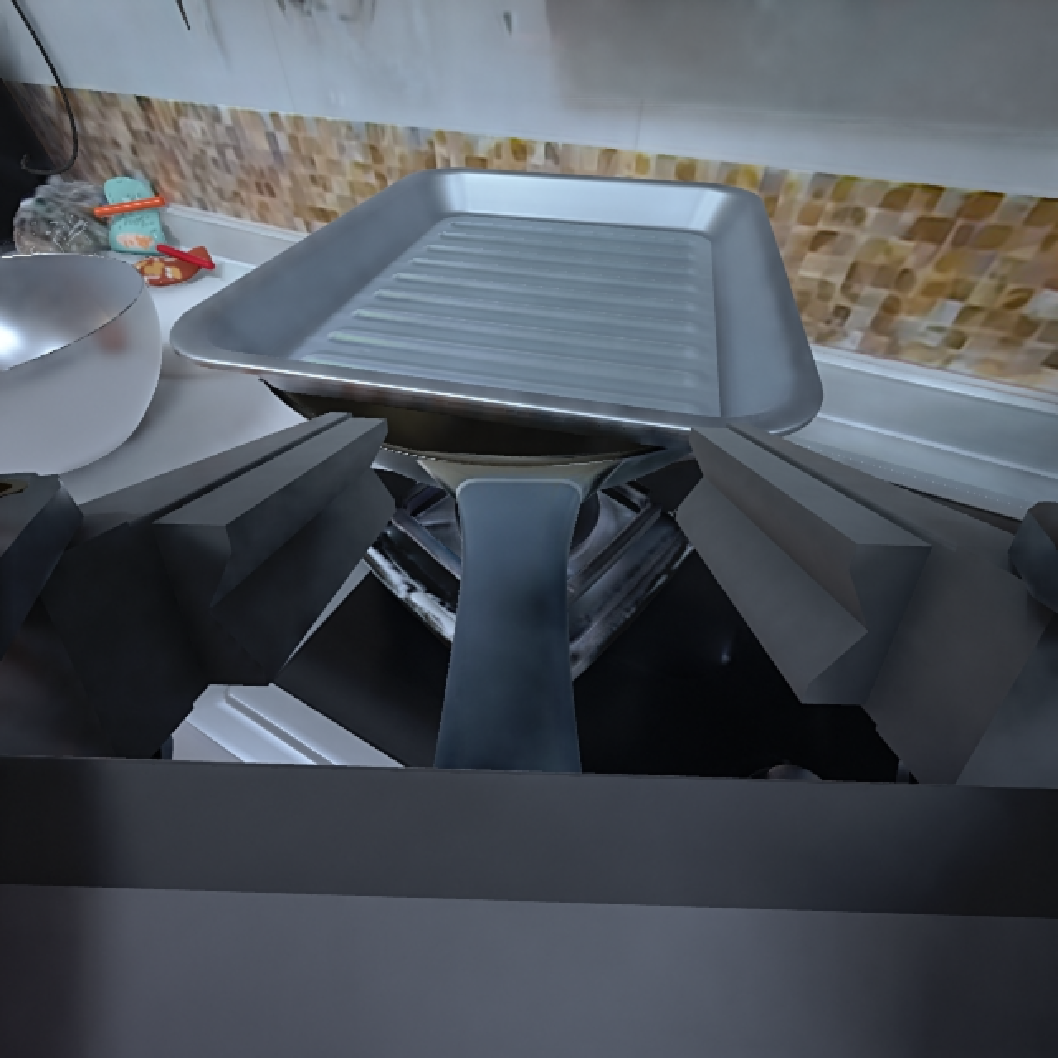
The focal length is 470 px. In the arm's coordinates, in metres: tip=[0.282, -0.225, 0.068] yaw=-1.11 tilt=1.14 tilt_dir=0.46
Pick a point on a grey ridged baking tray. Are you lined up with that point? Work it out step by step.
Grey ridged baking tray: pixel (595, 258)
Spot straight below the gripper: (534, 589)
Offset right in the image ≈ 0.042 m
Offset up in the image ≈ 0.306 m
Image right, in the arm's axes = (cos(yaw), sin(yaw)) = (cos(-1.11), sin(-1.11)) = (0.445, -0.896)
Image up, in the arm's axes = (-sin(yaw), cos(yaw)) = (0.896, 0.445)
Move = offset right × image right + offset up × image up = 0.042 × (0.445, -0.896) + 0.306 × (0.896, 0.445) = (0.293, 0.099) m
New position = tip + move = (0.282, -0.225) + (0.293, 0.099) = (0.575, -0.126) m
Distance to move = √(0.293² + 0.099²) = 0.309 m
Lined up (within 0.02 m)? 0.309 ≥ 0.02, so no
